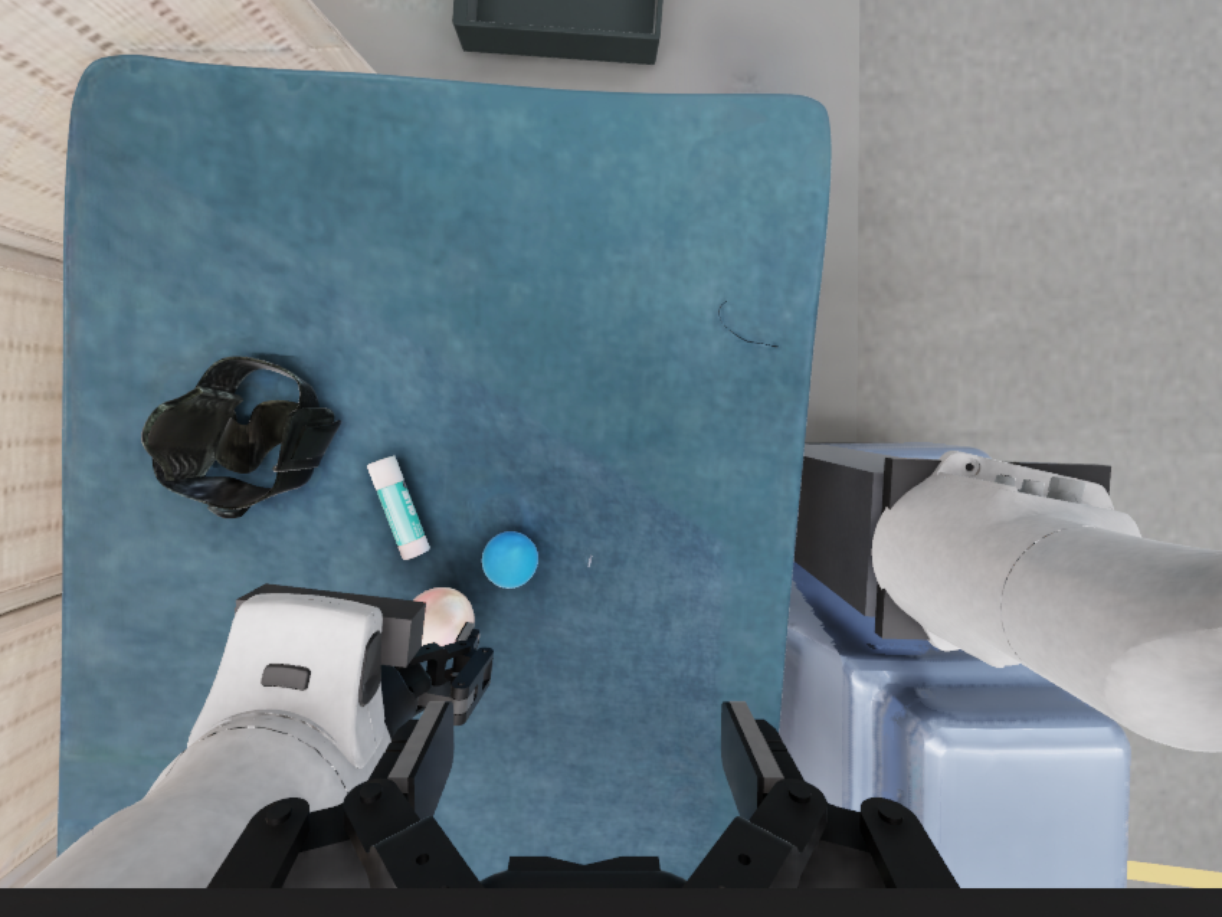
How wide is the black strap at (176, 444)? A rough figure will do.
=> 15 centimetres.
